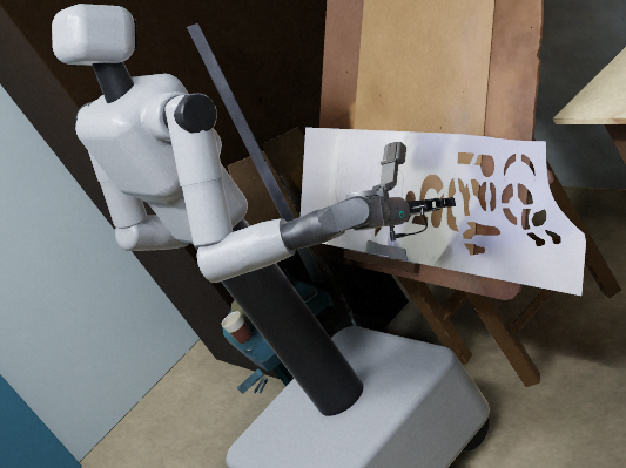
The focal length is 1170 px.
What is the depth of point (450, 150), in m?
2.648
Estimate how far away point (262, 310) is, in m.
2.703
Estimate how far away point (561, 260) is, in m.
2.343
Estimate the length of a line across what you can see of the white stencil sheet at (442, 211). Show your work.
Physical size ≈ 30.6 cm
Endpoints: (438, 267), (450, 134)
Size in pixels = √((450 - 438)² + (267 - 134)²) = 134 px
